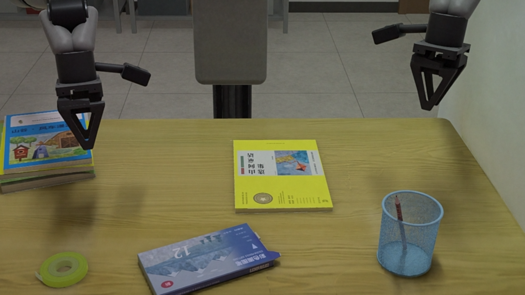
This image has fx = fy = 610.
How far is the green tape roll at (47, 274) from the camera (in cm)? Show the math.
True size ≈ 7.5 cm
Opposite edges: (36, 276), (87, 263)
Apparent size = √((87 - 36)² + (276 - 263)²) = 53 px
Depth = focal length · true size / apparent size = 610 · 7.5 / 53 = 86.3 cm
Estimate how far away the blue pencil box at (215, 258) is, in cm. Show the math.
True size ≈ 18.8 cm
Opposite edges: (146, 278), (264, 245)
Apparent size = √((264 - 146)² + (278 - 245)²) = 123 px
Depth = focal length · true size / apparent size = 610 · 18.8 / 123 = 93.2 cm
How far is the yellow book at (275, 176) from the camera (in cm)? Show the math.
True size ≈ 17.1 cm
Opposite edges: (234, 177), (324, 175)
Apparent size = √((324 - 234)² + (177 - 175)²) = 90 px
Depth = focal length · true size / apparent size = 610 · 17.1 / 90 = 115.9 cm
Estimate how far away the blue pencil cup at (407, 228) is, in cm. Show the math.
True size ≈ 13.2 cm
Opposite edges: (396, 275), (416, 191)
Apparent size = √((416 - 396)² + (275 - 191)²) = 86 px
Depth = focal length · true size / apparent size = 610 · 13.2 / 86 = 93.6 cm
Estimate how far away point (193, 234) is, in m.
1.001
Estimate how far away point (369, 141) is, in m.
1.281
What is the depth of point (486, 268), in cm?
93.7
